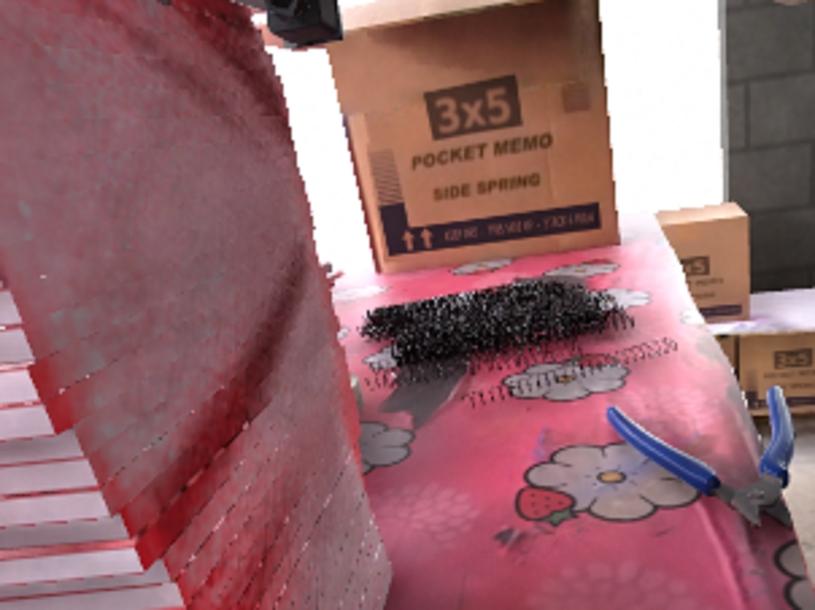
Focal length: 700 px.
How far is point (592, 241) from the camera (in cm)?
83.7
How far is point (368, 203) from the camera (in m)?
0.85
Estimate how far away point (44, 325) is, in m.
0.11
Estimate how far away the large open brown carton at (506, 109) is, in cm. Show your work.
Physical size ≈ 30.2 cm
Edges: (345, 129), (606, 97)
Size in pixels = √((606 − 345)² + (129 − 97)²) = 263 px
Distance = focal length × physical size ÷ size in pixels = 700 × 30.2 ÷ 263 = 80.4 cm
